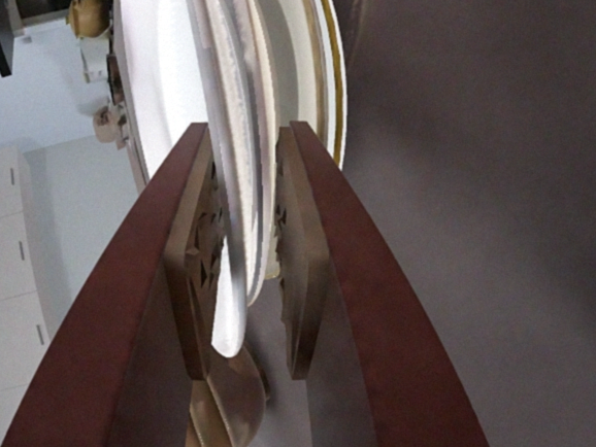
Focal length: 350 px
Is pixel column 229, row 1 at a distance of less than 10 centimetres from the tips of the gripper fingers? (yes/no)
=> Yes.
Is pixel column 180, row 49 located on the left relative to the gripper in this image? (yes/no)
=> Yes.
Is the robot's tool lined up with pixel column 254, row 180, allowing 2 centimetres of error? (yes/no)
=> Yes.
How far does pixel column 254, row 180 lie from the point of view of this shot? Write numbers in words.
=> Nine centimetres.
